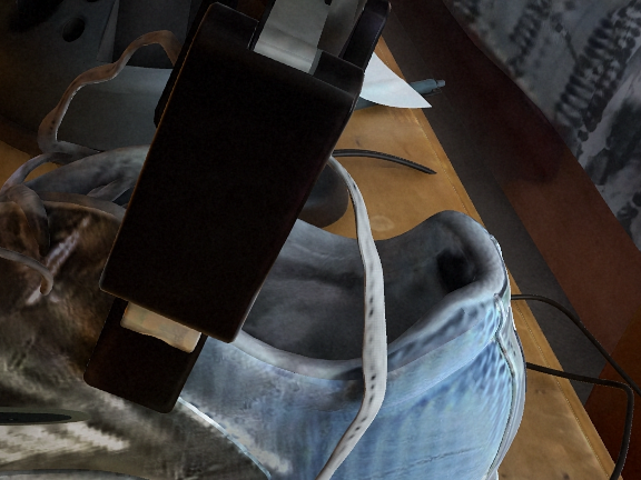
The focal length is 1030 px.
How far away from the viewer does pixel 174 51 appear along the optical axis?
22.2 centimetres

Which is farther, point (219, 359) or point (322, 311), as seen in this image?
point (322, 311)

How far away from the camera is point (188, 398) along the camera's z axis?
0.23 meters

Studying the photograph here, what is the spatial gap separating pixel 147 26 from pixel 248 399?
1.150 feet

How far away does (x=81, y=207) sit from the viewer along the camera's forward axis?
228 millimetres

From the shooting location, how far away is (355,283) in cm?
28.4

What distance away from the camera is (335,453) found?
22.7 centimetres

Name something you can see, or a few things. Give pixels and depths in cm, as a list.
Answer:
- black cord [413,166]: 60.0 cm
- black cable [563,375]: 44.9 cm

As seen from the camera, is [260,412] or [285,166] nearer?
[285,166]

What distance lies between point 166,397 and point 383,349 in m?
0.05

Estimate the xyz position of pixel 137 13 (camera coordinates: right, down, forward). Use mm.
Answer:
(-95, -118, 535)

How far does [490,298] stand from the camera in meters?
0.23

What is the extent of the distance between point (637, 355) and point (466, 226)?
0.45 metres

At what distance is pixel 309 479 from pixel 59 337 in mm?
67

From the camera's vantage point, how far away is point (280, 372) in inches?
9.02

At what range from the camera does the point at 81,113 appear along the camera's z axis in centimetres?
51.3

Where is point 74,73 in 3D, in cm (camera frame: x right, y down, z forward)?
(-12.1, -8.2, 50.5)

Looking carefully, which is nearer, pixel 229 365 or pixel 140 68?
pixel 229 365
